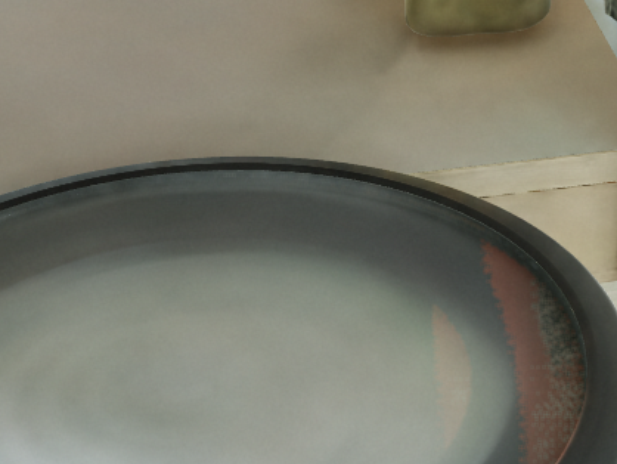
The spot at pixel column 359, row 439 has a depth from the camera of 0.608 m.
The distance from the camera to the spot at pixel column 164, row 280 comes out to 0.697 m.
In this image, the depth of the spot at pixel column 102, row 435 is roughly 0.619 m.
Going straight from the spot at pixel column 164, row 280 to the spot at pixel column 359, row 439 covers 0.121 m.
Seen from the camera, the spot at pixel column 357, row 27 lies at a depth of 0.878 m.
The distance between the lens and the spot at pixel column 242, row 142 is 0.806 m.
The spot at pixel column 496, row 362 appears at a camera distance of 0.637 m.
The range from the camera to the spot at pixel column 400, row 325 is 0.662 m.
